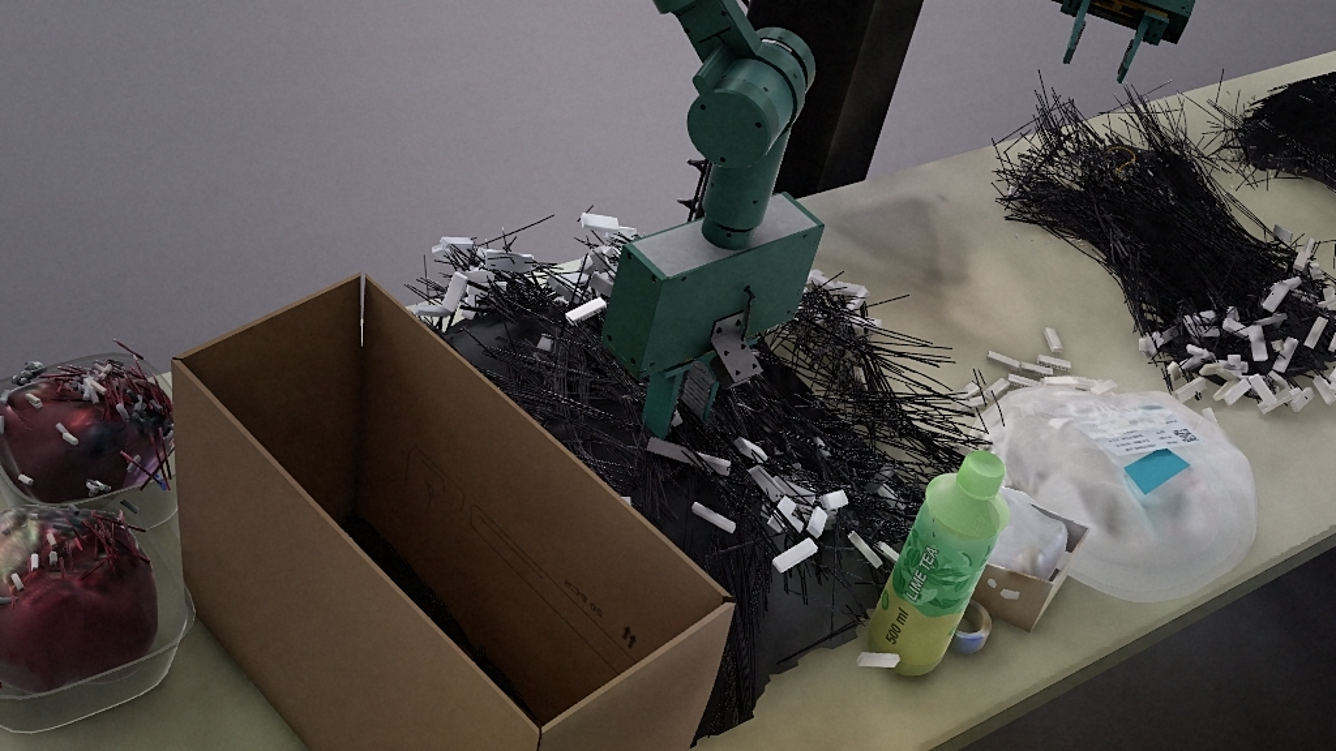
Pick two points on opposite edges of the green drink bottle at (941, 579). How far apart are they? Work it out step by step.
Actual size ≈ 6.1 cm
Endpoints: (897, 560), (971, 593)
Apparent size = √((971 - 897)² + (593 - 560)²) = 81 px
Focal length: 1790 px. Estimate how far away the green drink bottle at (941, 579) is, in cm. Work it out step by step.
Distance = focal length · actual size / apparent size = 1790 · 6.1 / 81 = 134.8 cm
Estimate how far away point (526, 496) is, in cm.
120.6
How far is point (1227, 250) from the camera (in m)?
1.92
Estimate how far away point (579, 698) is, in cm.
125.2
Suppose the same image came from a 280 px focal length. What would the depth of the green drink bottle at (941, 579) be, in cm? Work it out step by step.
Distance = focal length · actual size / apparent size = 280 · 6.1 / 81 = 21.1 cm
